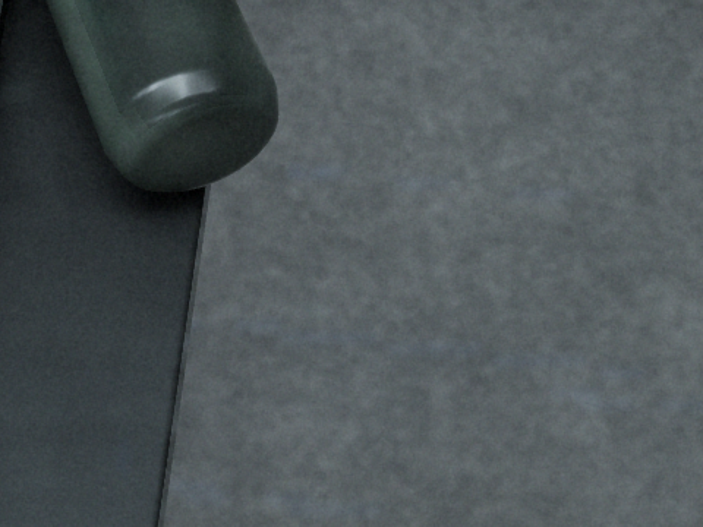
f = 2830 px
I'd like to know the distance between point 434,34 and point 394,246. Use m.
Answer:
0.15 meters
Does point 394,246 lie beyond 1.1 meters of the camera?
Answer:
yes
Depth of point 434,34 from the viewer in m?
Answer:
1.71 meters
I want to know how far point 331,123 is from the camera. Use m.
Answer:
1.68 meters
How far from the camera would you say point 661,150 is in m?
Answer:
1.68 meters
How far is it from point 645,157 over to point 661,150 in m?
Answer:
0.01 meters
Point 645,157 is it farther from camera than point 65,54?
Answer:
yes
